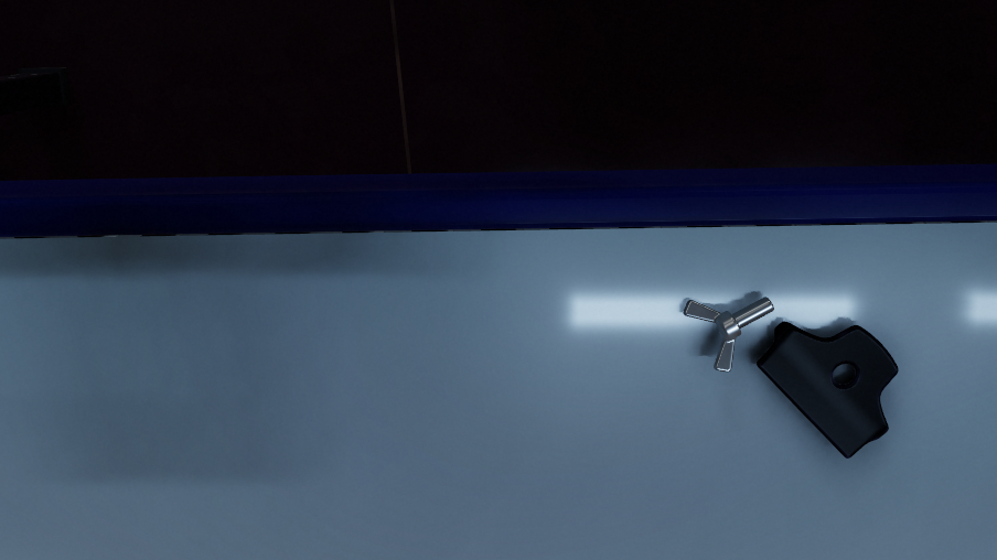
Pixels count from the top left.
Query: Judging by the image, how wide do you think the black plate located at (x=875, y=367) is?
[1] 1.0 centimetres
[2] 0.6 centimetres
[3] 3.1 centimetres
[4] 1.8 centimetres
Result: 3
